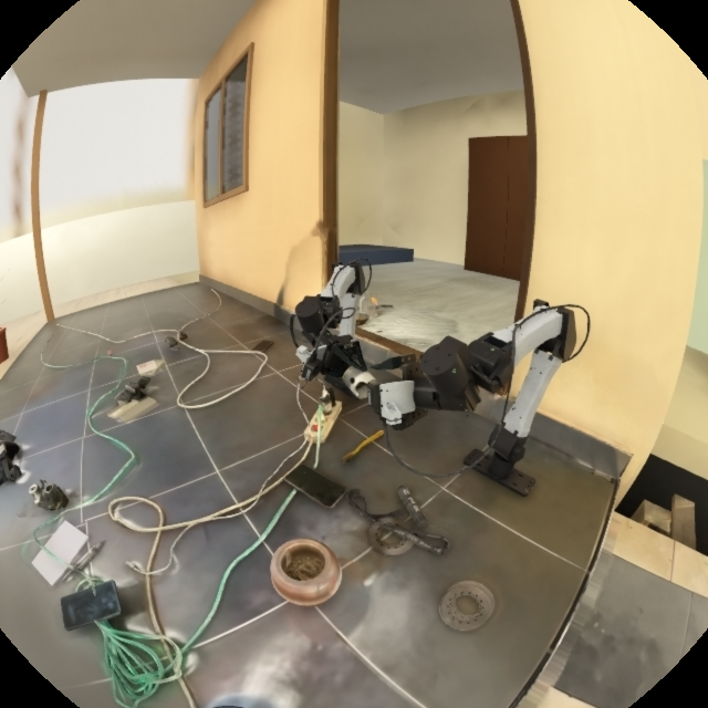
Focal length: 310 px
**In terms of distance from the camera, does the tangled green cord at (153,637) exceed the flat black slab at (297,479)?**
no

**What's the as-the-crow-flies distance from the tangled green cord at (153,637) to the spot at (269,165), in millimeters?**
Just about 2073 millimetres.

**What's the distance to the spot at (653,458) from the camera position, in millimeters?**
Somewhere near 1011 millimetres.

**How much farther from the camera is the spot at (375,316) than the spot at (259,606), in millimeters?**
The gap is 1301 millimetres.

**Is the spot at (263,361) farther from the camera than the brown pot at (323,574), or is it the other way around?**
The more distant is the spot at (263,361).

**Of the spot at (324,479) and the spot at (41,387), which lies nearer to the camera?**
That's the spot at (324,479).

